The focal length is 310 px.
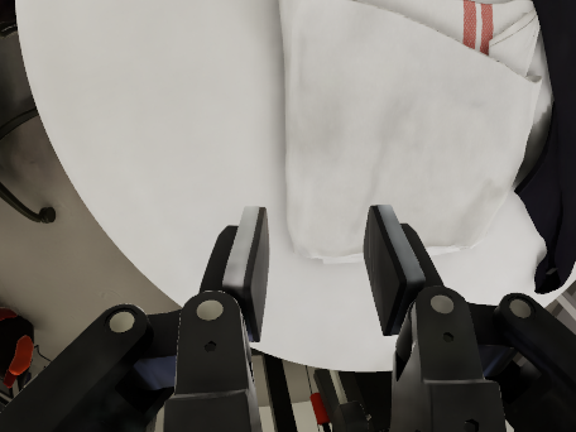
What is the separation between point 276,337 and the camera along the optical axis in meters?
0.245

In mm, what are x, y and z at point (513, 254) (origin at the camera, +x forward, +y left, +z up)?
(258, -234, -47)

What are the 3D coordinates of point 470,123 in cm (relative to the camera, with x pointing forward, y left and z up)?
(15.5, -11.0, 5.3)

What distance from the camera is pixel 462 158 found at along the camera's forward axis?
16.8 cm

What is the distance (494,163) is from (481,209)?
37 mm

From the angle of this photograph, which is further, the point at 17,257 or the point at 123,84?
the point at 17,257

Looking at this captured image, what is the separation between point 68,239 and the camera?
3.234 feet

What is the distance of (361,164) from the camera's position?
0.157 m

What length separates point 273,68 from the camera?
0.129 meters

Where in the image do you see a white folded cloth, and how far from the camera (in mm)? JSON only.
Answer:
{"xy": [356, 65], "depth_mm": 126}

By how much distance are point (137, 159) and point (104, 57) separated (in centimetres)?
5.5

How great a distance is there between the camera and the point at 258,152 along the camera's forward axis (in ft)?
0.498

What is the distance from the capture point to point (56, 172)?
2.738 ft

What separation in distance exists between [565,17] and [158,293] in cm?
140.1

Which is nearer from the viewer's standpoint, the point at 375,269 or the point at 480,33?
the point at 375,269

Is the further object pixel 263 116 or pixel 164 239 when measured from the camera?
pixel 164 239

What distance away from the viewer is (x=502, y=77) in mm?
138

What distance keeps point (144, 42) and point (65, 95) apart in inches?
1.99
